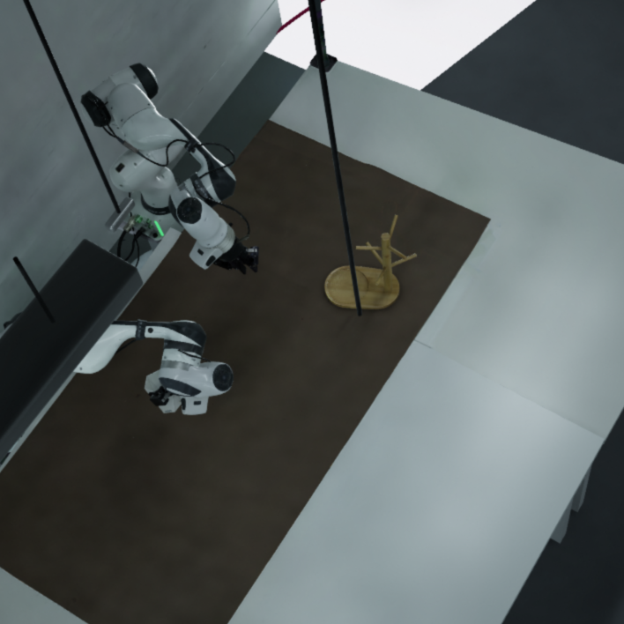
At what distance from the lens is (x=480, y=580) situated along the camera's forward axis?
335.3cm

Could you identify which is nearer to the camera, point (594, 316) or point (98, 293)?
point (98, 293)

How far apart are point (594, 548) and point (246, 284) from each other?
1406 millimetres

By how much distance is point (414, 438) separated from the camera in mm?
3557

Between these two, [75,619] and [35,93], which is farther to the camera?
[35,93]

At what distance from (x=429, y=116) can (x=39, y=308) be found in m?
2.60

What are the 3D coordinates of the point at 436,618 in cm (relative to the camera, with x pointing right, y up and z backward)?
(32.0, -78.6, -331.9)

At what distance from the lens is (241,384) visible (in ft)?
12.12

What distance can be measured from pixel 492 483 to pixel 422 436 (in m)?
0.23

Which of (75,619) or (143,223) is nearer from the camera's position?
(75,619)

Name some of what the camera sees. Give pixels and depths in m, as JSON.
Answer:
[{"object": "wooden rack", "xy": [382, 286], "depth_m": 3.780}]

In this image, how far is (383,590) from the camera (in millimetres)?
3367

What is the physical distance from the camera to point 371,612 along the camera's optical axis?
10.969 ft

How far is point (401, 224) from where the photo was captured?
389.0 centimetres

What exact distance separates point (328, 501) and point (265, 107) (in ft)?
6.80

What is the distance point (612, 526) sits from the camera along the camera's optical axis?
13.615 ft

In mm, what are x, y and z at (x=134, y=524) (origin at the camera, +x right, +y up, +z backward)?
(-484, -579, -3526)

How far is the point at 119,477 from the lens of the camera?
3.60m
